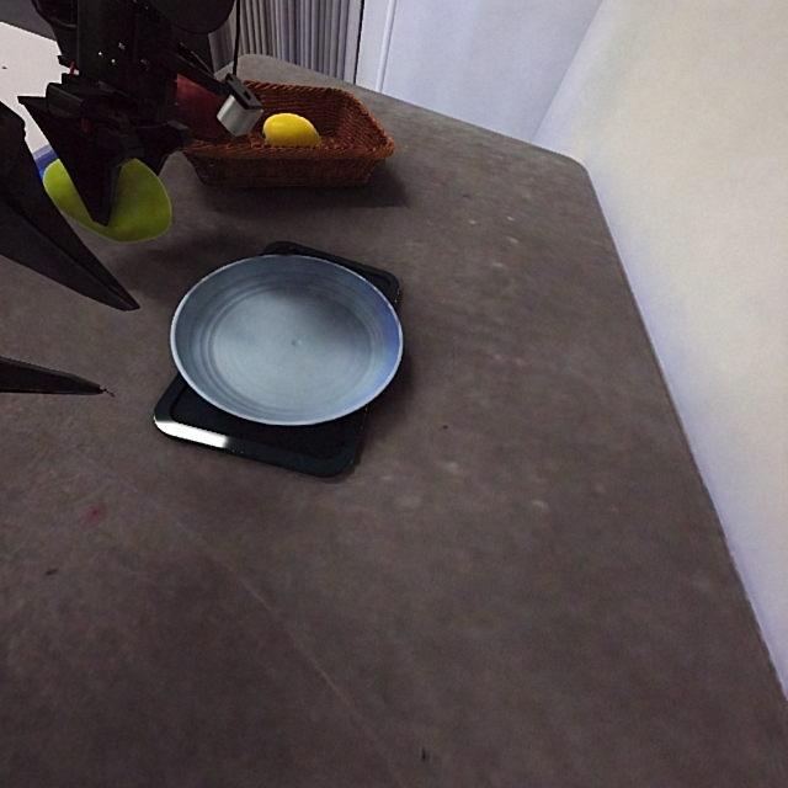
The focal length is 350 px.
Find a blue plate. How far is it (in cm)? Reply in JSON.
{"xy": [301, 325], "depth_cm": 34.6}
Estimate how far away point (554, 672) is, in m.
0.245
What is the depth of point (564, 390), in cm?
39.6
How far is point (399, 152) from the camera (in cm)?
63.3
